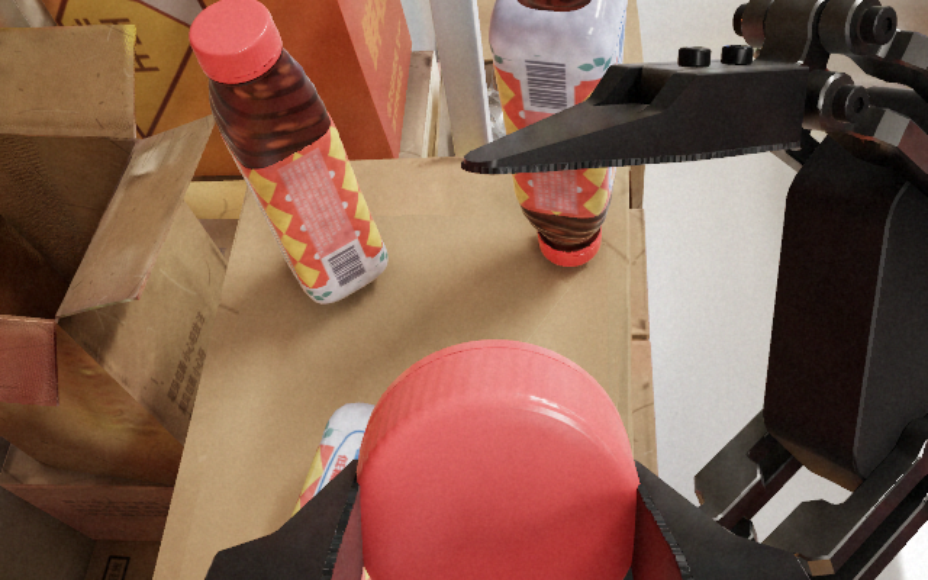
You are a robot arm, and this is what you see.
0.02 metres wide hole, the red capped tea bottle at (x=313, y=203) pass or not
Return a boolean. False
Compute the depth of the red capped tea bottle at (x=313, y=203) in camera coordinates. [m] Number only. 0.488
